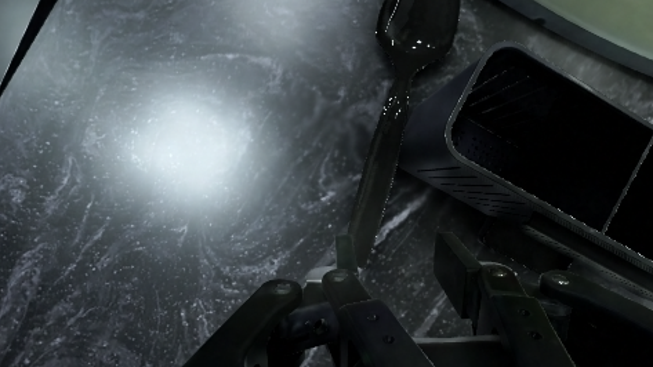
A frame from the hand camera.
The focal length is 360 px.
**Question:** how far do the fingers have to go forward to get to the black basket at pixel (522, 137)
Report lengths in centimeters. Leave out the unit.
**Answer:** 9.9

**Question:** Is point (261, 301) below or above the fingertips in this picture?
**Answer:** below

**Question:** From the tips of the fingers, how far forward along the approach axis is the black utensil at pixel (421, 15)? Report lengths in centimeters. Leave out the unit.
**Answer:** 13.5

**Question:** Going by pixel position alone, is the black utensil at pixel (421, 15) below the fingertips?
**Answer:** no

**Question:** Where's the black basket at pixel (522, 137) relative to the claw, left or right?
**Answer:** right

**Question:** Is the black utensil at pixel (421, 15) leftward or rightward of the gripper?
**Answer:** right

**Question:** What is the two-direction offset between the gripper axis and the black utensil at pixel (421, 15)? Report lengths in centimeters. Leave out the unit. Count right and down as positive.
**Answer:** (4.2, -12.1)

